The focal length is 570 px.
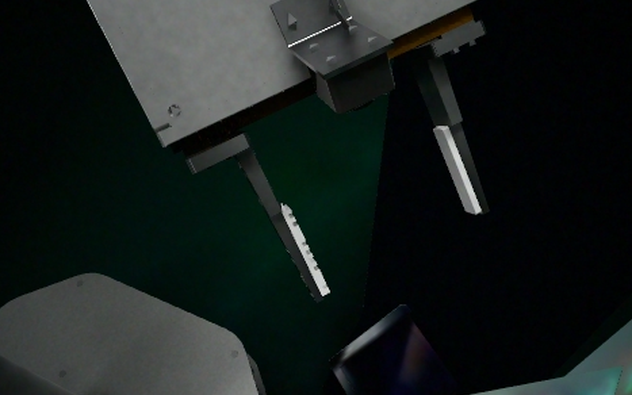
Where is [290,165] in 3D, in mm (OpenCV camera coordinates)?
(-75, -93, 1655)

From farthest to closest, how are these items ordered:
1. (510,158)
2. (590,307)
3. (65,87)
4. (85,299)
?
(65,87)
(510,158)
(590,307)
(85,299)

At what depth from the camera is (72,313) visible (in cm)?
106.4

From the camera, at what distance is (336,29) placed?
0.709 ft

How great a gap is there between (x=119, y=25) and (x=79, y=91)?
6.200 ft

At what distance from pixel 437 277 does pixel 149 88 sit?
1.28 meters

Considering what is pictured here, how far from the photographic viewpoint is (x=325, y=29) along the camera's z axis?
0.22 m

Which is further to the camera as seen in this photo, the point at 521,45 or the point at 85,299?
the point at 521,45

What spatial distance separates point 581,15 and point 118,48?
196.4 centimetres

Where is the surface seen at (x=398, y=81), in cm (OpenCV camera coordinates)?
(25.9, -36.3, 178.0)

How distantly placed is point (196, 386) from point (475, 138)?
1.06 meters

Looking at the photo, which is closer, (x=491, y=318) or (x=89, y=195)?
(x=491, y=318)

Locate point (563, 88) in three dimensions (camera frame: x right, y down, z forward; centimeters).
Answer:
(73.9, -32.5, 169.3)

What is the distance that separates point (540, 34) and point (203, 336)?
145.0 cm

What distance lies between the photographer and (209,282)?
4.859 ft

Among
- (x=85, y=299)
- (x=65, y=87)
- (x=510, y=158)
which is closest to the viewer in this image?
(x=85, y=299)

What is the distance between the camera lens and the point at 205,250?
153.3 centimetres

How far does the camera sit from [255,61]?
216 mm

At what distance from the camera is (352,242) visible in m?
1.50

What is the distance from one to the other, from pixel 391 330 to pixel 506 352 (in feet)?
0.91

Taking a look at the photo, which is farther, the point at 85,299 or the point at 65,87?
the point at 65,87

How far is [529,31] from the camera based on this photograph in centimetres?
183.4

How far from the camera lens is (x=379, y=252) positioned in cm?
147.0
